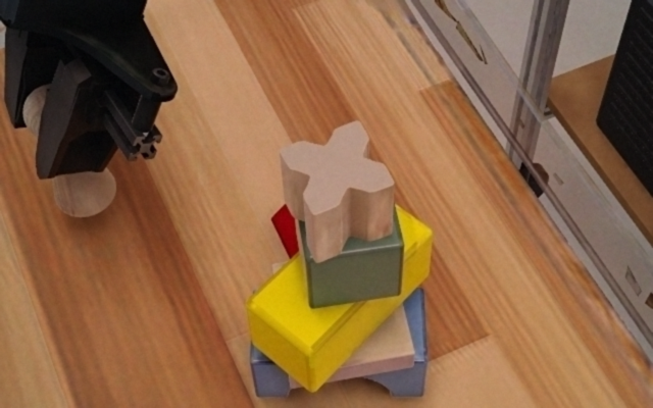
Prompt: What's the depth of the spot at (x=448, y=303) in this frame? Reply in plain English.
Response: 0.408 metres.

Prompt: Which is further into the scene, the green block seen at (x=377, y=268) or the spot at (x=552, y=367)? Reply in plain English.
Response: The spot at (x=552, y=367) sits farther back.

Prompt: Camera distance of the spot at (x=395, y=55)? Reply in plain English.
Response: That's 0.479 metres.

